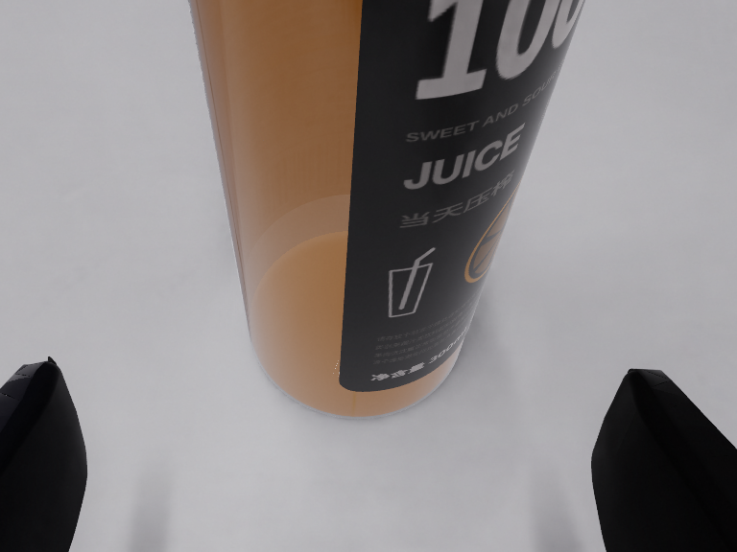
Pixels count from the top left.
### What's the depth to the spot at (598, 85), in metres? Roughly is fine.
0.23 metres

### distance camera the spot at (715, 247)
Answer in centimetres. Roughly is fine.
20 centimetres

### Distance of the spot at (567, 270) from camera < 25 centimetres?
yep

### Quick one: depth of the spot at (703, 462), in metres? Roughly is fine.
0.08 metres

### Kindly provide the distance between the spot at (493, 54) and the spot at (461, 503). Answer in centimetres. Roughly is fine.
11 centimetres

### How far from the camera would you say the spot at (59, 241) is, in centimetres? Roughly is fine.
19 centimetres

